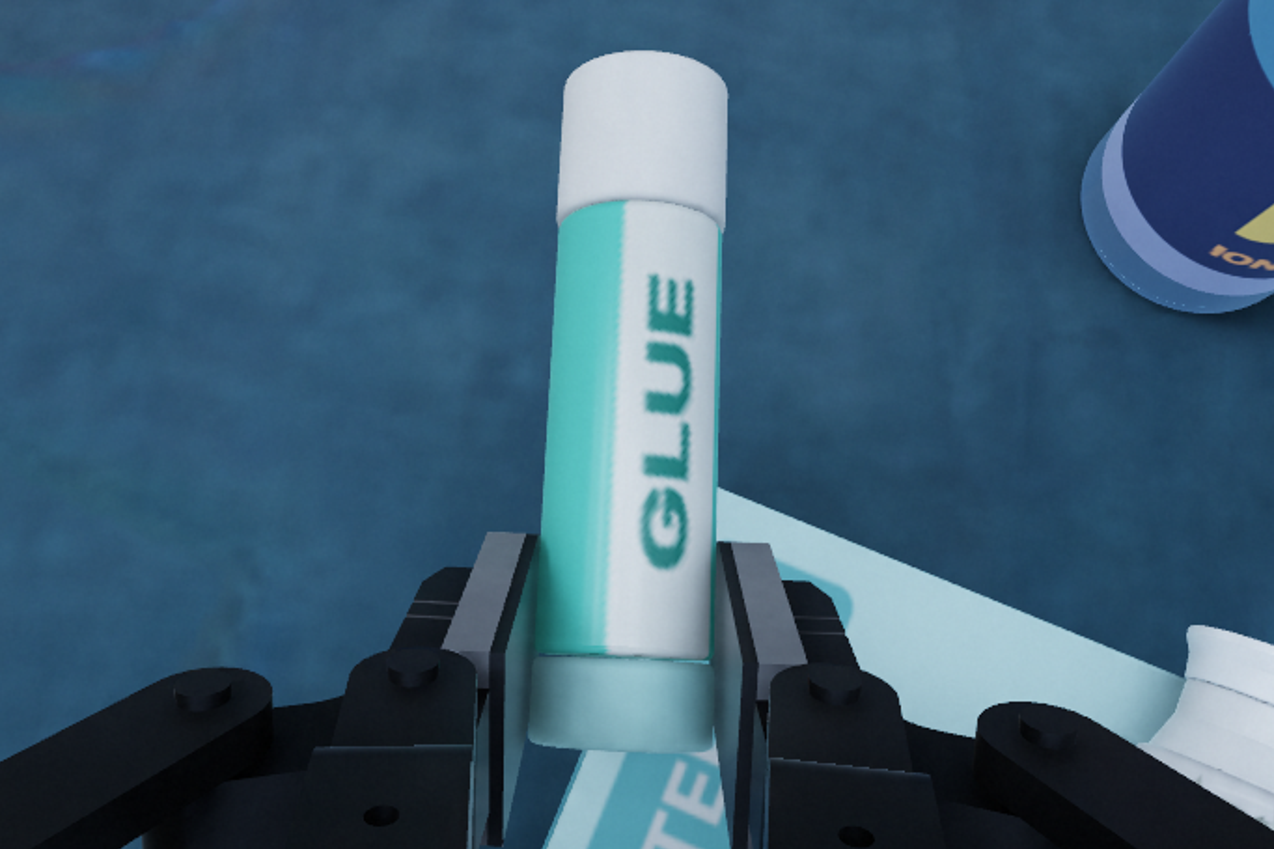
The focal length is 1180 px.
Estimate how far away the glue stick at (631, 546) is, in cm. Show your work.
Real size ≈ 6.9 cm
Opposite edges: (619, 751), (652, 201)
Size in pixels = √((652 − 619)² + (751 − 201)²) = 551 px
Distance = focal length × real size / size in pixels = 1180 × 6.9 / 551 = 14.8 cm
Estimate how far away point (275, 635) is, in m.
0.320
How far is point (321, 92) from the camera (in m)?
0.362
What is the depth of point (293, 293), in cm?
34.5
